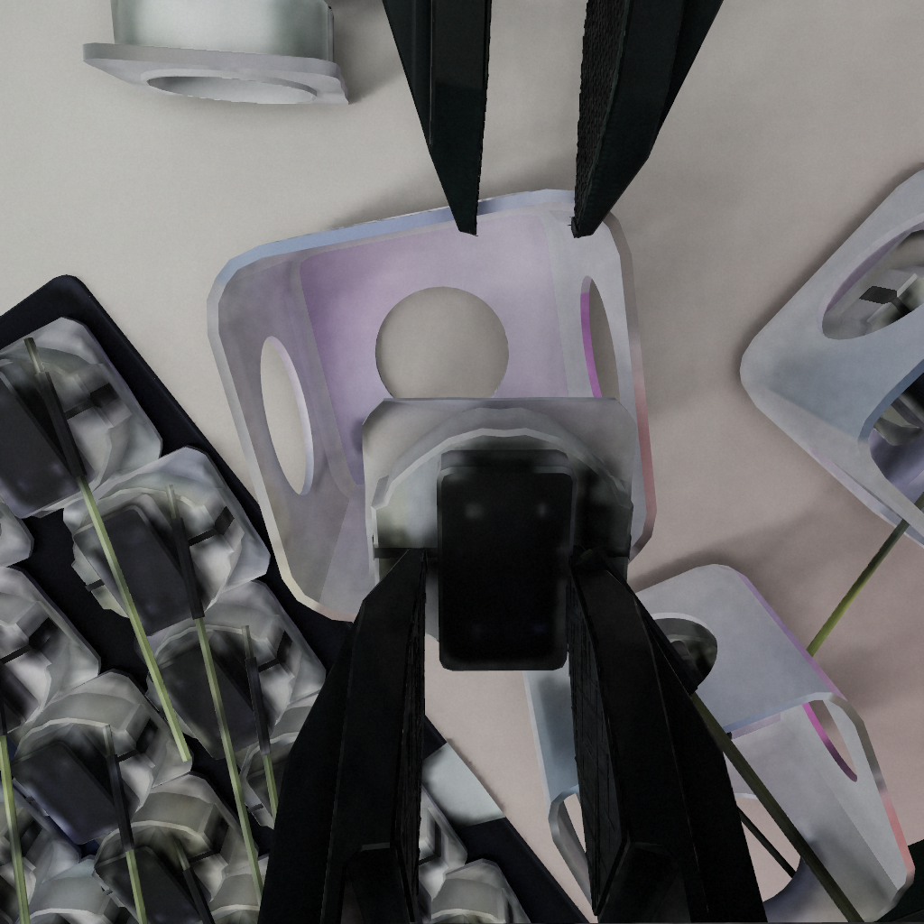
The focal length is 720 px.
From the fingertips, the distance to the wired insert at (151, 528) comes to 12.2 centimeters.
